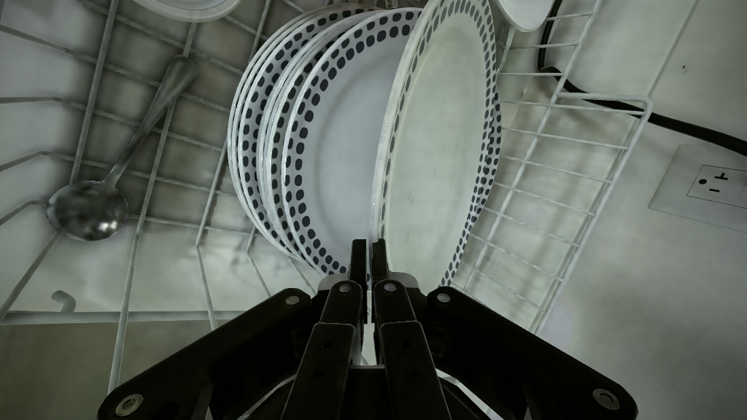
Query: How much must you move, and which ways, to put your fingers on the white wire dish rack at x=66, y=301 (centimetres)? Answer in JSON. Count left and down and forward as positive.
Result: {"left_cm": 17.9, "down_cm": 3.9, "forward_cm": 1.1}
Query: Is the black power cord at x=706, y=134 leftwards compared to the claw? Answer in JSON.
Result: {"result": false}
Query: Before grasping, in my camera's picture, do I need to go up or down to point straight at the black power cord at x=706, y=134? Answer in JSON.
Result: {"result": "up"}
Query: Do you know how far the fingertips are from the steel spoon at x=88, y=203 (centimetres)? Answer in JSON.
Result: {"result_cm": 22.7}
